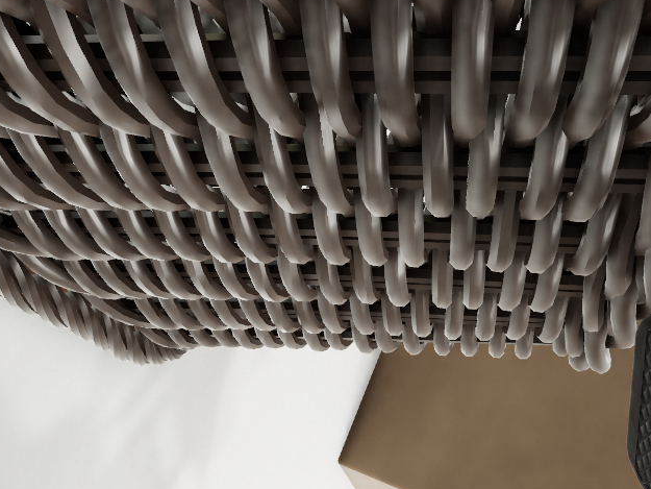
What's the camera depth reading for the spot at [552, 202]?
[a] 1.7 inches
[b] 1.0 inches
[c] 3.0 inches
c
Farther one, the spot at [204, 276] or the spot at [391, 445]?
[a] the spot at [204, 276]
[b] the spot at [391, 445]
b
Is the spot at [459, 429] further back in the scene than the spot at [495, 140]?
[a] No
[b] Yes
b
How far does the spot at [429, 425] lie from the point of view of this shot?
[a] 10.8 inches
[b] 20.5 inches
b
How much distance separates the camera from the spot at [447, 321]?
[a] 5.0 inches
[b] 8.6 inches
a
